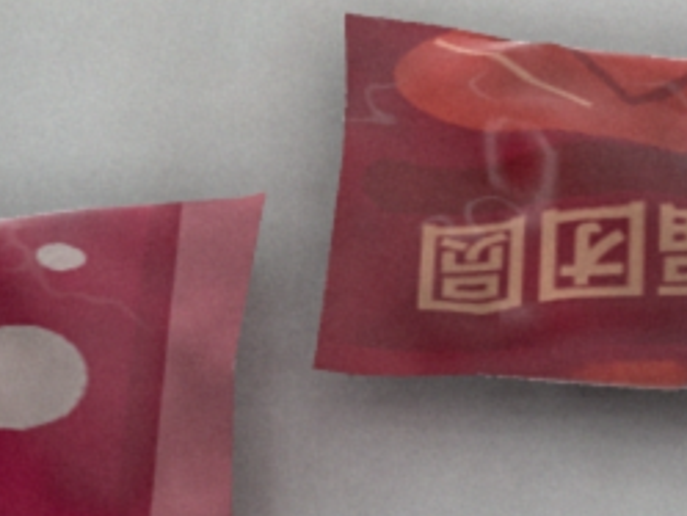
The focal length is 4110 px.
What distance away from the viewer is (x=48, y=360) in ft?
1.347

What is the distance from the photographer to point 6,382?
408mm

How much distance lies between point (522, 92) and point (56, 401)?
0.062 m

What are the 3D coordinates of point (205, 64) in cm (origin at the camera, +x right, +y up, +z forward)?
(-1.5, 2.1, 45.5)

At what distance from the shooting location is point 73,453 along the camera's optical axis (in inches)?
15.91

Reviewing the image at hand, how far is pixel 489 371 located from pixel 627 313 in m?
0.015

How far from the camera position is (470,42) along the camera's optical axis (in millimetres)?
441

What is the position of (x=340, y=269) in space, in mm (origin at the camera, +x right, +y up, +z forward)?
(0, -1, 419)

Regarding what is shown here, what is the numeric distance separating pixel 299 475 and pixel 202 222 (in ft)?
0.096

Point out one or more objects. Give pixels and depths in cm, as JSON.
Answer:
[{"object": "dark red packet", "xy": [553, 246], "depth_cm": 41.8}]

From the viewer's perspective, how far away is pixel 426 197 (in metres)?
0.425

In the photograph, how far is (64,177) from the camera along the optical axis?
444mm

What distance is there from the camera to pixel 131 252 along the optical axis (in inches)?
16.65

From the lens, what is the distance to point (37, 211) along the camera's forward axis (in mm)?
441
